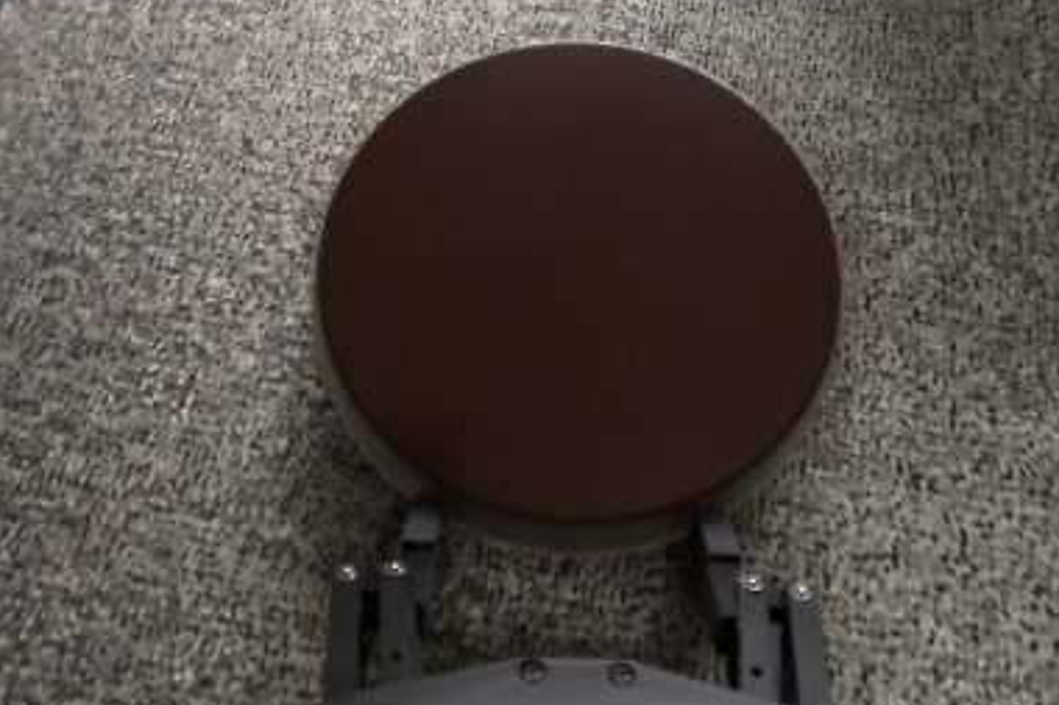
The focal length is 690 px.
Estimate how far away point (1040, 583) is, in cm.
17.9
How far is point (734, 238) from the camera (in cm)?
18.7
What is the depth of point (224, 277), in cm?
20.8
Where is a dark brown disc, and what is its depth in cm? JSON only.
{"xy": [597, 399], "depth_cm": 17.3}
